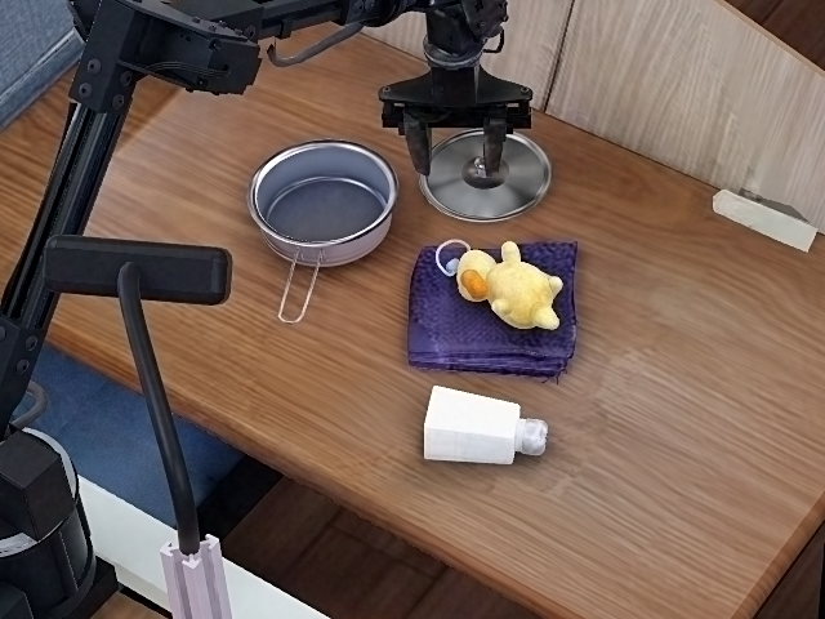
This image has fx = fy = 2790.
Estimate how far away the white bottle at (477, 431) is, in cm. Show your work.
True span ≈ 7.6 cm
Edges: (425, 420), (545, 447)
Span in pixels = √((545 - 425)² + (447 - 420)²) = 123 px
Depth = focal length × true span / span in pixels = 2790 × 7.6 / 123 = 172.4 cm
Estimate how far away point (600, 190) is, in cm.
188.4
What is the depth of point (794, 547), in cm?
167.3
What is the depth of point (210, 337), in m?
1.811
